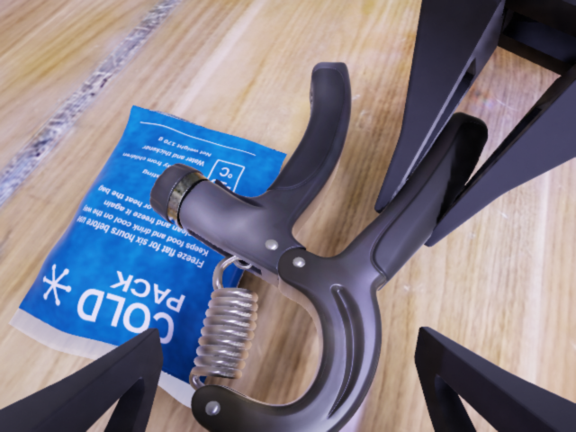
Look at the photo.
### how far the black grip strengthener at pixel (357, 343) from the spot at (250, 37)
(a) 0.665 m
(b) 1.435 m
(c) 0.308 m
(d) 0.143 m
(c)

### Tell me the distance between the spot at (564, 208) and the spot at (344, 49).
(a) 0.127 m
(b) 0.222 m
(b)

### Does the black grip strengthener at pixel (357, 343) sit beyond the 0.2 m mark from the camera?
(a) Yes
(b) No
(b)

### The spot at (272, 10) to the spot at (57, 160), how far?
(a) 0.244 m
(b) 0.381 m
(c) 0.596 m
(a)

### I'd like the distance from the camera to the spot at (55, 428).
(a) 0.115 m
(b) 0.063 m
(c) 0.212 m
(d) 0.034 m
(b)

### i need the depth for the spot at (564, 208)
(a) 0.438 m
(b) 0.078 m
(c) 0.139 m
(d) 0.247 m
(d)

